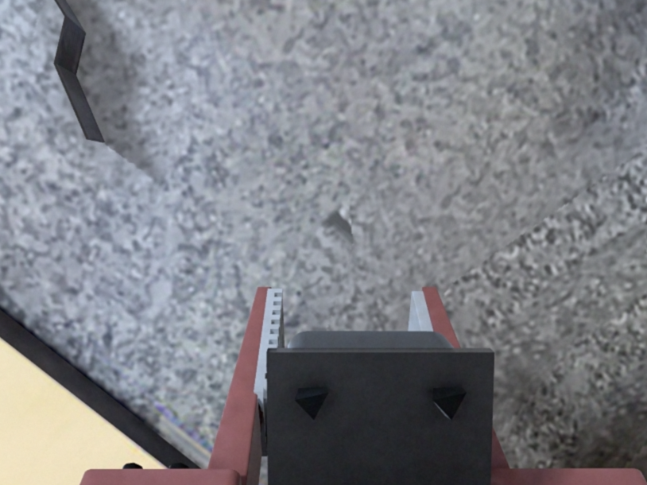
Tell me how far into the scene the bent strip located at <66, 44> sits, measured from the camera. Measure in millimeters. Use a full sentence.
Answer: The bent strip located at <66, 44> lies at roughly 199 mm from the camera.
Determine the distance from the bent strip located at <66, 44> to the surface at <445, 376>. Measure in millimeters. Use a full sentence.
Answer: The bent strip located at <66, 44> and the surface at <445, 376> sit about 179 mm from each other.
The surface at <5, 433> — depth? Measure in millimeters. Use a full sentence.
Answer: The surface at <5, 433> has a depth from the camera of 211 mm.
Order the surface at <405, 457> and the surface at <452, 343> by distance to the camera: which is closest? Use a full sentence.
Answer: Of the two, the surface at <405, 457> and the surface at <452, 343>, the one nearest the camera is the surface at <405, 457>.
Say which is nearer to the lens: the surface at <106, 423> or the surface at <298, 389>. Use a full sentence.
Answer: In this photo, of the surface at <106, 423> and the surface at <298, 389>, the one closer to the camera is the surface at <298, 389>.
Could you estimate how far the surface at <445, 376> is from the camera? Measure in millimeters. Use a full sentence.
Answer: From the lens, the surface at <445, 376> is about 72 mm away.
